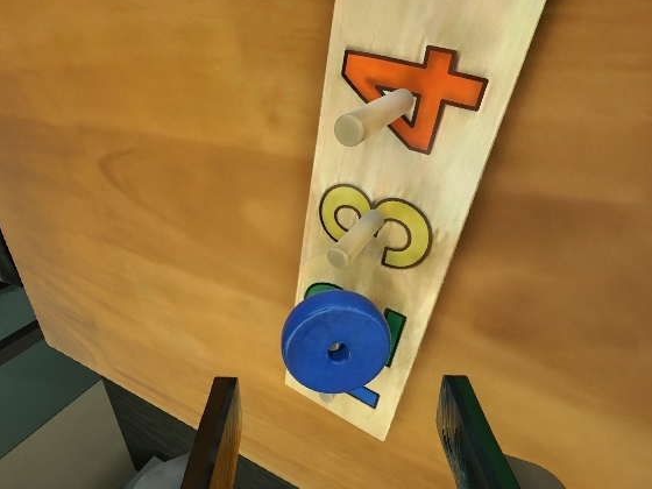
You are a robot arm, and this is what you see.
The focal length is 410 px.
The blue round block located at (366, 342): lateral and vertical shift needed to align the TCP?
right by 1.0 cm, up by 0.8 cm
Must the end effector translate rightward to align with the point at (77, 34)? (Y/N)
N
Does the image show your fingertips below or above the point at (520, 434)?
above
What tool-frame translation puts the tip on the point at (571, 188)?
right by 6.5 cm, up by 6.4 cm, forward by 0.9 cm
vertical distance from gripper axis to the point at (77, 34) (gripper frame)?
up by 10.6 cm
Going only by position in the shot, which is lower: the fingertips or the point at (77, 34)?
the fingertips
